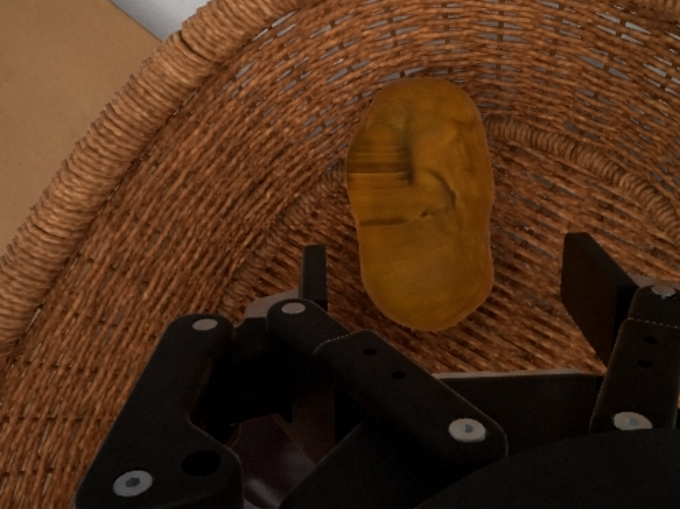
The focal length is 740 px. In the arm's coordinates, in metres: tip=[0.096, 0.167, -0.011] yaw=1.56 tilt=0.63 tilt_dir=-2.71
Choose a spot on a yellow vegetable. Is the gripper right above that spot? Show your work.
Yellow vegetable: at (433, 284)
Going straight down, the gripper lands at: (455, 273)
Error right in the picture ≈ -0.007 m
Error up in the picture ≈ -0.003 m
Picture right, in the arm's axes = (cos(yaw), sin(yaw)) = (cos(1.56), sin(1.56)) = (0.011, 1.000)
Picture up, in the arm's axes = (-sin(yaw), cos(yaw)) = (-1.000, 0.011)
Move = error right × picture right + error up × picture up = -0.007 × (0.011, 1.000) + (-0.003) × (-1.000, 0.011) = (0.003, -0.007) m
Target = tip + move = (0.096, 0.167) + (0.003, -0.007) = (0.099, 0.160) m
Length of the move = √(0.003² + (-0.007)²) = 0.008 m
Lined up (within 0.02 m)? 0.008 < 0.02, so yes
